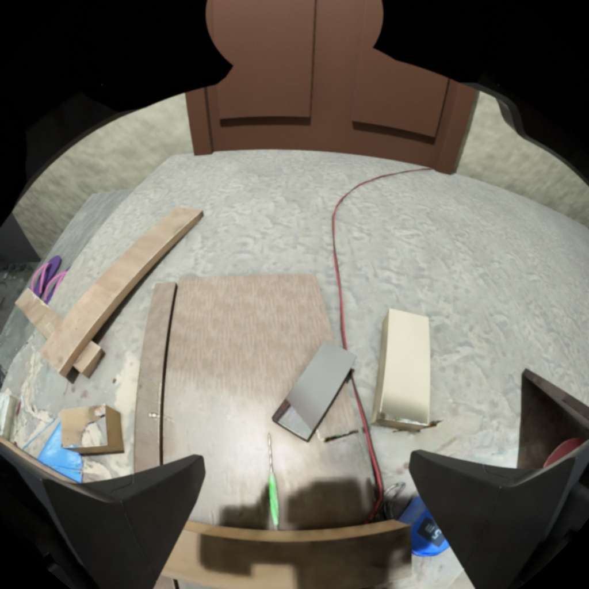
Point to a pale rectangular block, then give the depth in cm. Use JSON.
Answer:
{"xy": [399, 354], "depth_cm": 28.2}

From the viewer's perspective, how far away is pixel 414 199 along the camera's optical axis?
0.603 m

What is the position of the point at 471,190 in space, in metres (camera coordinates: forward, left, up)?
(0.714, -0.640, 0.378)

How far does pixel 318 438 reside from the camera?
0.767 feet

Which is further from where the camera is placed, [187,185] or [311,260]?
[187,185]

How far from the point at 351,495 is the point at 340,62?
98.4 centimetres

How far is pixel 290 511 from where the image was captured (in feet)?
0.601

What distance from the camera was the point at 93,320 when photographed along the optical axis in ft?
0.983

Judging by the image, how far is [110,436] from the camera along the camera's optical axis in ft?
0.671

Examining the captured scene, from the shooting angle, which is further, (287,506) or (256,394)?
(256,394)

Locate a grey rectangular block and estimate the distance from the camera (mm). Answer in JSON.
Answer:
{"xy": [326, 385], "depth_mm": 255}

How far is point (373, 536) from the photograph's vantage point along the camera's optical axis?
0.132 metres

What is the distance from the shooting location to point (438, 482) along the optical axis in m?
0.062

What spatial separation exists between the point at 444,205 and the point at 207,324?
2.212 ft

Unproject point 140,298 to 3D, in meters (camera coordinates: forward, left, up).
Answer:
(0.369, 0.254, -0.007)

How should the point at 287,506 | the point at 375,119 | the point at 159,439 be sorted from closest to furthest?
the point at 287,506
the point at 159,439
the point at 375,119

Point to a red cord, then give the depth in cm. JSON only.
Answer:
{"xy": [361, 408], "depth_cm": 27.1}

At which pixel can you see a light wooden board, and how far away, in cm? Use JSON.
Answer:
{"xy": [97, 307], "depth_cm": 31.6}

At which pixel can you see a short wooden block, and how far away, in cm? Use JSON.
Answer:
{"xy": [95, 435], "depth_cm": 19.5}

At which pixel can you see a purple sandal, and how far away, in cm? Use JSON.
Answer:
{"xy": [48, 267], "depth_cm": 61.0}

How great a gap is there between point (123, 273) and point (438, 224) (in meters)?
0.677

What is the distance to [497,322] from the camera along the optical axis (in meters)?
0.352

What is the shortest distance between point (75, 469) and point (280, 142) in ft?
3.257
